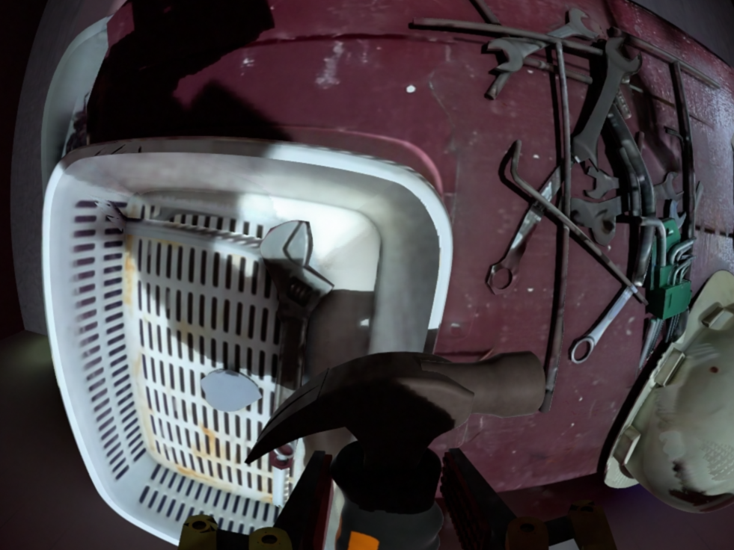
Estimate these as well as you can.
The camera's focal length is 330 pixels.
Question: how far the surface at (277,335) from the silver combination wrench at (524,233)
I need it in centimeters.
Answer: around 19.3 centimeters

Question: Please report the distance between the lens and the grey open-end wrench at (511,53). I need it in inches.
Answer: around 7.2 inches

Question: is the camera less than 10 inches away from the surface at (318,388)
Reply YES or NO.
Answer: YES

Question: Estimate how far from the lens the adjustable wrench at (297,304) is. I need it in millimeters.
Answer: around 217 millimeters

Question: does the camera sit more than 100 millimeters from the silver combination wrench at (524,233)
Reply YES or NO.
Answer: YES

